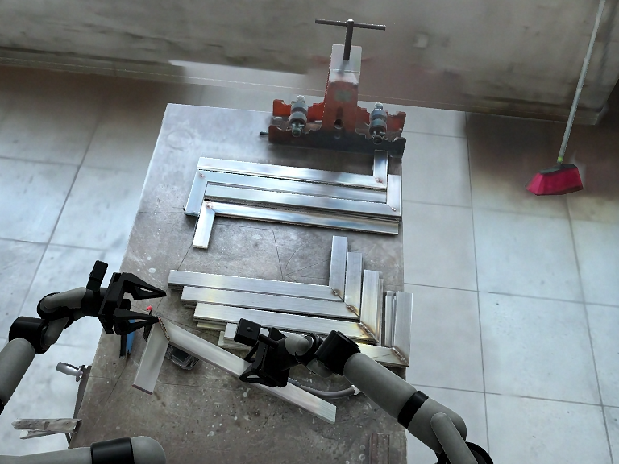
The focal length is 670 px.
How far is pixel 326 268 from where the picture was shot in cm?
176.2

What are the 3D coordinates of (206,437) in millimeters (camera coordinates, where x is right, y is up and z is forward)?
(-225, -450, 1476)

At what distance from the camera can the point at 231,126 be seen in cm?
205.8

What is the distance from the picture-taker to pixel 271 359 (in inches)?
50.13

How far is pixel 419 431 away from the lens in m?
1.076

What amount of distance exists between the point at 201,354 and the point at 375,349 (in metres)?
0.471

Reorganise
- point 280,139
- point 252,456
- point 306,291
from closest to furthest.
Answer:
point 252,456
point 306,291
point 280,139

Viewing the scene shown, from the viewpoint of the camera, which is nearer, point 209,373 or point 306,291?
point 209,373

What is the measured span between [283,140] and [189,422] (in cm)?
87.8

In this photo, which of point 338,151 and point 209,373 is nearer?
point 209,373

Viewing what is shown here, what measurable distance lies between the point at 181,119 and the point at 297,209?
1.647ft

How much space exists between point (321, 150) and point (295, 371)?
72.3 centimetres

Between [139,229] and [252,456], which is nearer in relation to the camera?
[252,456]

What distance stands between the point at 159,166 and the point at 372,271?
696 millimetres

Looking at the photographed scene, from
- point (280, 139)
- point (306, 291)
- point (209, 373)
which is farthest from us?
point (280, 139)

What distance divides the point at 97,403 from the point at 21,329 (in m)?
0.361

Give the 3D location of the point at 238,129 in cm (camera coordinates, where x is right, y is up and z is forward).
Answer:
(-21.7, 31.2, 205.2)

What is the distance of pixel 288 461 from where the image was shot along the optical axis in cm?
145.4

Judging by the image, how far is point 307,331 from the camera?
5.308 ft

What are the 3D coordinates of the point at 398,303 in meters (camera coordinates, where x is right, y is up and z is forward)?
(0.221, -0.177, 1.674)

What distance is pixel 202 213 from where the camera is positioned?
1.837 meters

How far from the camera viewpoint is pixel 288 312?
1651 millimetres

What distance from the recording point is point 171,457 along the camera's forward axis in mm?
1445
